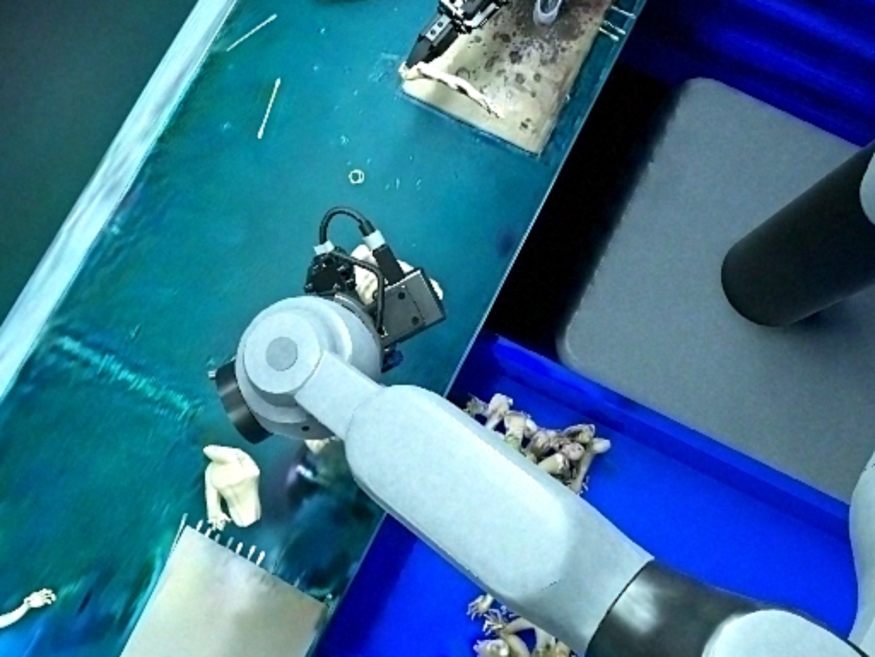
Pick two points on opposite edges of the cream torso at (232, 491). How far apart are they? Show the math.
Physical size: about 7.2 cm
Opposite edges: (230, 448), (234, 521)
Apparent size = sqrt((234 - 230)^2 + (521 - 448)^2) = 73 px
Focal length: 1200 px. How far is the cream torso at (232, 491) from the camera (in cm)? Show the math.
Distance = focal length * physical size / apparent size = 1200 * 7.2 / 73 = 118.4 cm
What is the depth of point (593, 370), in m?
1.61
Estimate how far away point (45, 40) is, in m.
1.32
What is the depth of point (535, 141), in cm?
125.0
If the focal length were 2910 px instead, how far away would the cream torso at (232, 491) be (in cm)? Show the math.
Distance = focal length * physical size / apparent size = 2910 * 7.2 / 73 = 287.0 cm
